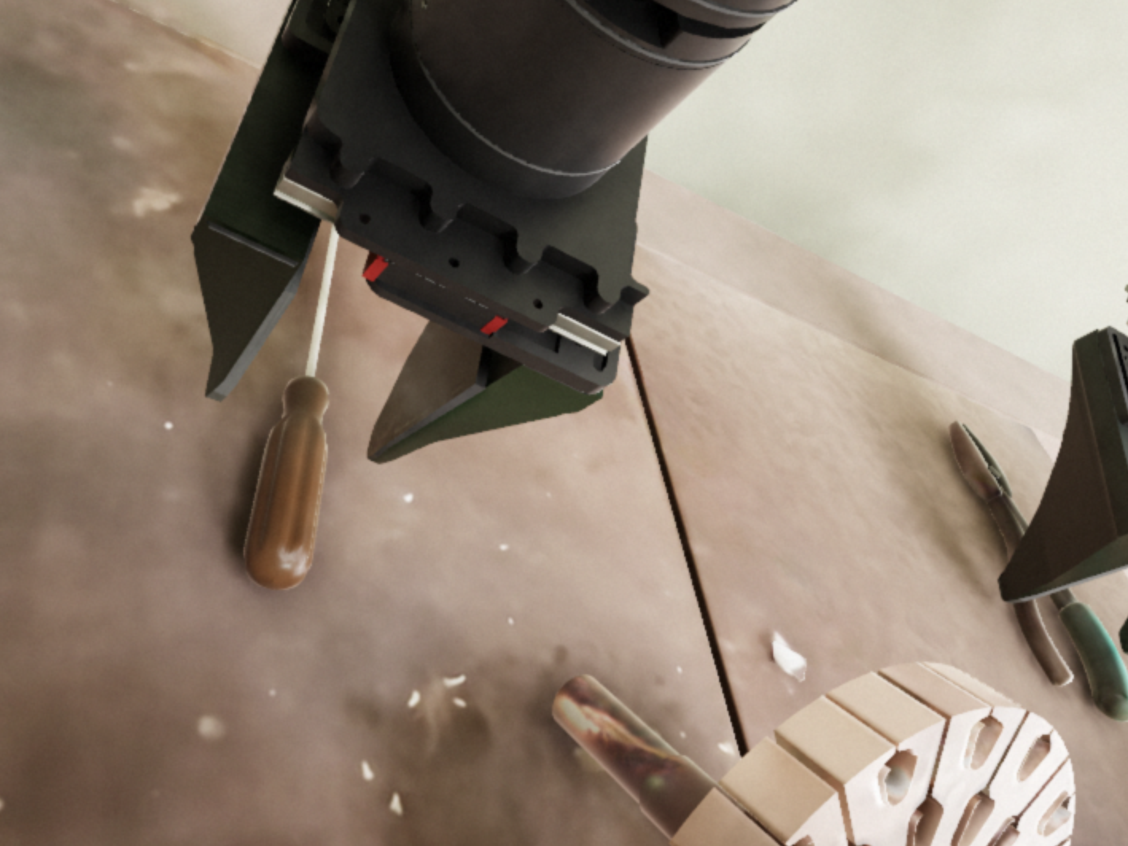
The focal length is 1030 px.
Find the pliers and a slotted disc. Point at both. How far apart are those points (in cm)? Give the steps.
Pliers: pixel (1087, 638), depth ≈ 48.3 cm
Slotted disc: pixel (879, 819), depth ≈ 18.7 cm
Gap across the image ≈ 22.2 cm
Depth gap = 48.3 - 18.7 = 29.6 cm
Straight-line distance = √(gap across the image² + depth gap²) = √(22.2² + 29.6²) = 37.0 cm
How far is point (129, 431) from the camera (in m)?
0.283
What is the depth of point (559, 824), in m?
0.271
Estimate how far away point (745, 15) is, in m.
0.170
